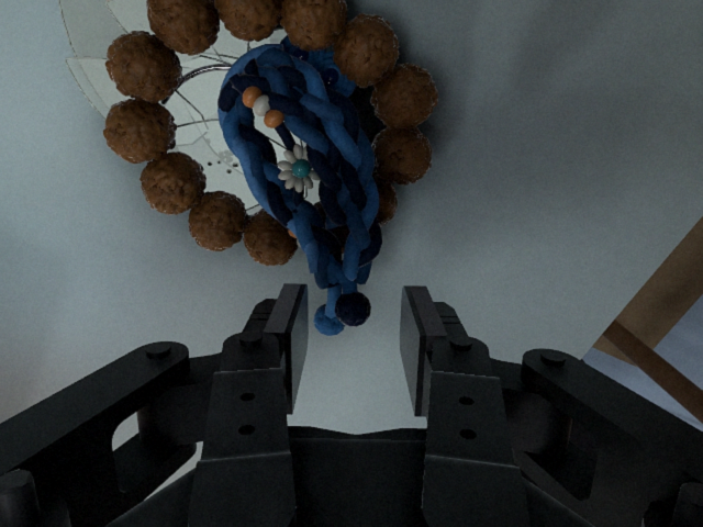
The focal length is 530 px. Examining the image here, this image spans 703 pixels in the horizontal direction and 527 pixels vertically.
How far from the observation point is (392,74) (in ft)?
0.506

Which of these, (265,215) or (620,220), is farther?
(620,220)

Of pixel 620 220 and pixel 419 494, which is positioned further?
pixel 620 220

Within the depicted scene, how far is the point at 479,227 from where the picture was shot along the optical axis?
195 millimetres

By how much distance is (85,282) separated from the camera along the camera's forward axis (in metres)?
0.195

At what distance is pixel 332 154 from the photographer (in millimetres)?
150

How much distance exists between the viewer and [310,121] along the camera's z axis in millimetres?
147

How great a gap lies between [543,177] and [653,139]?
39 millimetres

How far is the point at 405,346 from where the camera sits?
0.149 meters

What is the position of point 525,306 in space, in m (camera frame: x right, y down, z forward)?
(0.070, 0.018, 0.214)

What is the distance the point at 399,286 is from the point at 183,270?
0.267ft

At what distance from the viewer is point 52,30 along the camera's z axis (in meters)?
0.155

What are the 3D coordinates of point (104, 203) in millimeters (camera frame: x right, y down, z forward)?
(-84, -21, 181)

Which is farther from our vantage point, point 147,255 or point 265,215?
point 147,255

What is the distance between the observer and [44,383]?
0.703ft

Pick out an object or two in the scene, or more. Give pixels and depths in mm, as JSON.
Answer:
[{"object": "blue braided bracelet", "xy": [341, 169], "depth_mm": 154}, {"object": "brown bead bracelet", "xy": [399, 91], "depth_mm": 152}, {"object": "thin hoop bangle", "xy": [190, 76], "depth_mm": 158}]

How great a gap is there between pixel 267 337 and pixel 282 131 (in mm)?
62

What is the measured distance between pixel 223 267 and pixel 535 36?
0.131 metres
